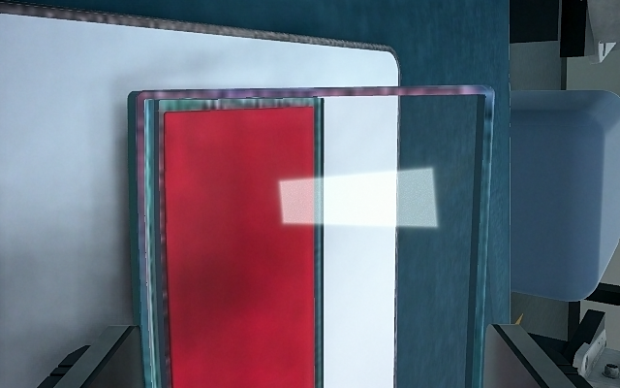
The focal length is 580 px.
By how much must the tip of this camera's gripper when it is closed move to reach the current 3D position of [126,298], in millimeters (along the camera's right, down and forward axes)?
(-49, -13, 3)

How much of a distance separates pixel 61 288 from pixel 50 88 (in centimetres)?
4.7

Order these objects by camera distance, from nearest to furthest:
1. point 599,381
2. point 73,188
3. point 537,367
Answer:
point 537,367 < point 73,188 < point 599,381

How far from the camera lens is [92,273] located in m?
0.14

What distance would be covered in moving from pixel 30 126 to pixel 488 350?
11.8cm

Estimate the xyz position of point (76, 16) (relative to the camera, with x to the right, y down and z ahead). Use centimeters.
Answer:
(-5.4, -4.1, 13.4)

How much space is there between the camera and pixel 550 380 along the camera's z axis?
111 millimetres

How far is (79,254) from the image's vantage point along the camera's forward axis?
0.14 m

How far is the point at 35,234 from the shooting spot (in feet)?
0.43

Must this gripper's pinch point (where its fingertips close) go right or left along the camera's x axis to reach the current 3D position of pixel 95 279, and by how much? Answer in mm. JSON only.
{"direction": "left", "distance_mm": 55}

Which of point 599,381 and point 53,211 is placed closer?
point 53,211

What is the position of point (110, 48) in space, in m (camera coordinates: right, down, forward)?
(-0.049, -0.036, 0.143)

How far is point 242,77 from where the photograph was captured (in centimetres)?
18.2

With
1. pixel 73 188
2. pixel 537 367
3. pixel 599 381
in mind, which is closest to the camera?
pixel 537 367

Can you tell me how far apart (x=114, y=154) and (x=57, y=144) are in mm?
16

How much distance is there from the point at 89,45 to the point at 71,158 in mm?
27

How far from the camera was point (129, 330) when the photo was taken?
13.7 cm

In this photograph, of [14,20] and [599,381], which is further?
[599,381]

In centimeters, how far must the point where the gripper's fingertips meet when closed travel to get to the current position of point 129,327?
4.6

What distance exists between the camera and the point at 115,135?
14.6cm

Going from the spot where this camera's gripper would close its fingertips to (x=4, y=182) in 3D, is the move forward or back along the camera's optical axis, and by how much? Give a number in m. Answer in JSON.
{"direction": "back", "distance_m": 0.026}

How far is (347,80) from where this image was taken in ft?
0.76

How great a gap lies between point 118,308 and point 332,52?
123 millimetres

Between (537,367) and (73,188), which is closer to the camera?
(537,367)

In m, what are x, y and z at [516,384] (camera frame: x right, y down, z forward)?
(0.043, 0.040, 0.122)

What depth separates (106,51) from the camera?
0.466 feet
